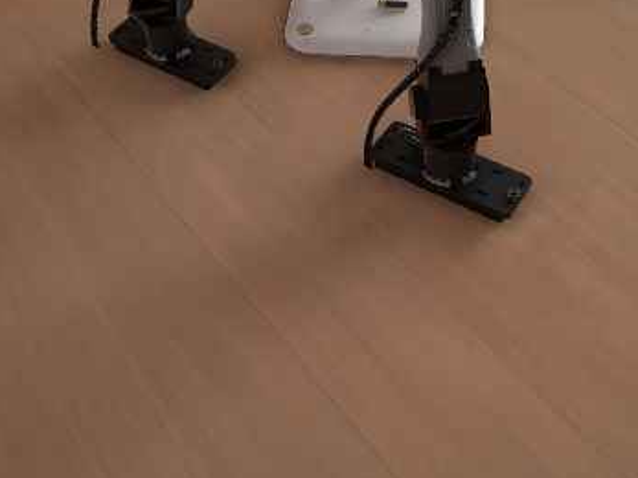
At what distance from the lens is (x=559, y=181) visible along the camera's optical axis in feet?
3.338

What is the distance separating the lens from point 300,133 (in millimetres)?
1095

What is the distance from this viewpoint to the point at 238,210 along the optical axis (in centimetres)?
102.0

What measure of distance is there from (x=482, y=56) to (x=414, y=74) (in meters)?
0.313

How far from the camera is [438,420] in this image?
32.90 inches

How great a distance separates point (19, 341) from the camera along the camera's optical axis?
3.026 feet

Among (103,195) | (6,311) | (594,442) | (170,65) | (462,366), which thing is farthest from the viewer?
(170,65)

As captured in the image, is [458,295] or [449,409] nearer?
[449,409]

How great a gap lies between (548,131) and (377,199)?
0.253 m

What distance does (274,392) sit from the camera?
0.865 m

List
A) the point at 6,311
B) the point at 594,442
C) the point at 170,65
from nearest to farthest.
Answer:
the point at 594,442
the point at 6,311
the point at 170,65

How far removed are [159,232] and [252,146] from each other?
0.588 ft

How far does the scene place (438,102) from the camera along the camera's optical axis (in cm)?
91.1

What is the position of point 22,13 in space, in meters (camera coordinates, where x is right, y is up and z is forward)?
(-0.474, 0.361, 1.291)

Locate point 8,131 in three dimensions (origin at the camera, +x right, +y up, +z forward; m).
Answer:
(-0.435, 0.151, 1.130)

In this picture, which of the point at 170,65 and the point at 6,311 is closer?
the point at 6,311

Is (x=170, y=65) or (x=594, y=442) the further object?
(x=170, y=65)

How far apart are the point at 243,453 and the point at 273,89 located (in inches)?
21.28

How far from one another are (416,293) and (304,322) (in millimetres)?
134

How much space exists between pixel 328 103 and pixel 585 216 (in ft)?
1.241

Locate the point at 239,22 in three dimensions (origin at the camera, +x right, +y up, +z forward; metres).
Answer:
(-0.122, 0.333, 1.244)

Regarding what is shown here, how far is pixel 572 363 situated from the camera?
86.6 centimetres

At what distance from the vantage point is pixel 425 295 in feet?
3.044
